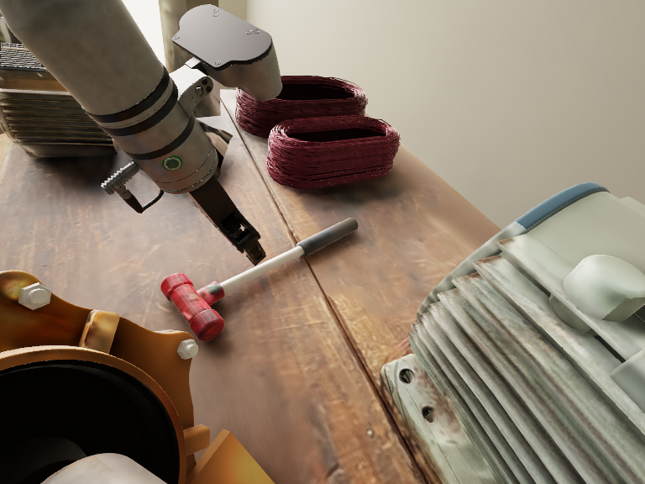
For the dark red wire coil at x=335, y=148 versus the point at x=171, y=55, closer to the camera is the dark red wire coil at x=335, y=148.
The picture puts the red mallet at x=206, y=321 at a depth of 0.355 m.
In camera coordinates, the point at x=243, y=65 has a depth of 0.243 m.
